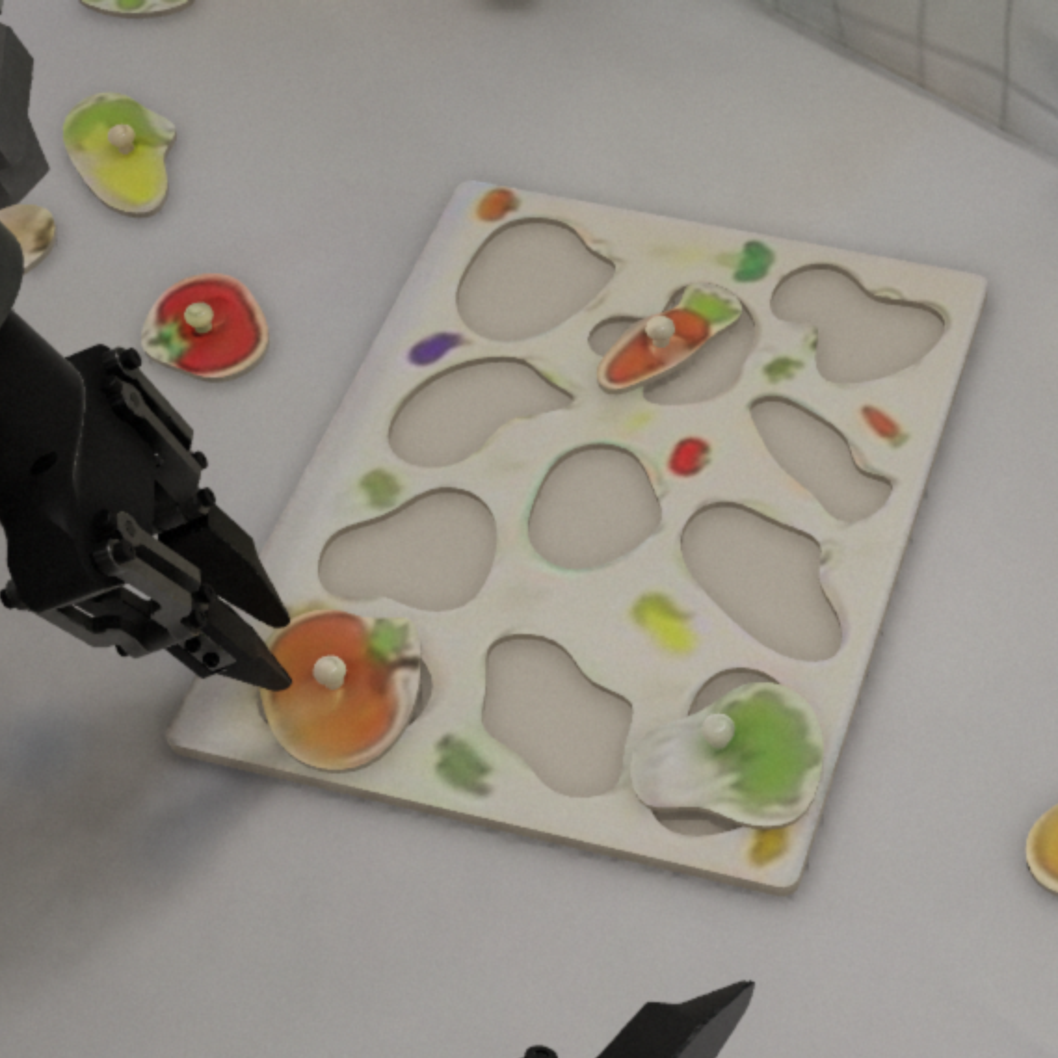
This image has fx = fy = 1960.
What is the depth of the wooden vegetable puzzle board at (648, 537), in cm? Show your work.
Real span ≈ 23.7 cm
Endpoints: (325, 434), (886, 613)
Span in the image = sqrt((886 - 325)^2 + (613 - 434)^2) = 589 px
Distance = focal length * real span / span in the image = 1960 * 23.7 / 589 = 78.9 cm
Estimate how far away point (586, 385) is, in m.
0.788
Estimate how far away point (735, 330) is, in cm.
80.6
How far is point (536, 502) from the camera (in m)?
0.762
